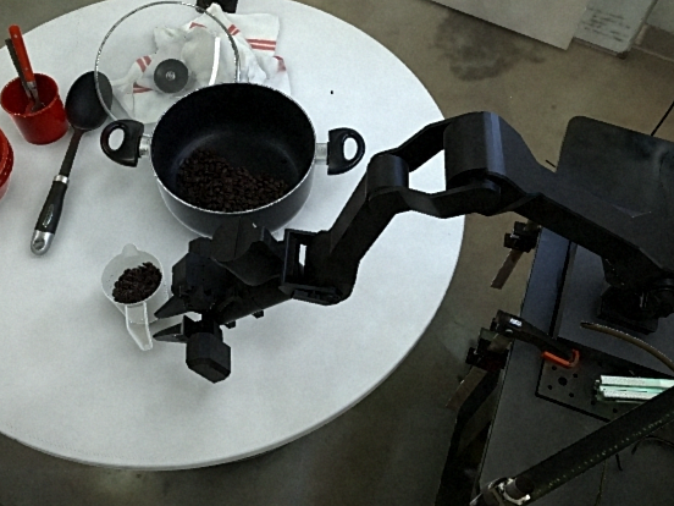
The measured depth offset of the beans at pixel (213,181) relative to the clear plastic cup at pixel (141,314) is 18 centimetres.
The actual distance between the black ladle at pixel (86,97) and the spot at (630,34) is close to 185 centimetres.
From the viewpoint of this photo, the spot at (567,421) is 77 centimetres away.
